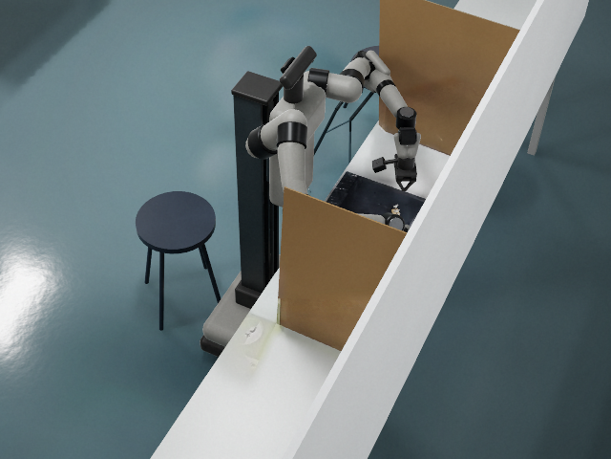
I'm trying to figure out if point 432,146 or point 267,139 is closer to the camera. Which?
point 267,139
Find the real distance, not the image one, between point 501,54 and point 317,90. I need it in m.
about 0.62 metres
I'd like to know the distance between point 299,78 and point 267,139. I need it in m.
about 0.20 metres
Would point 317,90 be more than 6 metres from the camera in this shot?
nope
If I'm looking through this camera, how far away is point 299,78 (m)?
about 2.90 metres
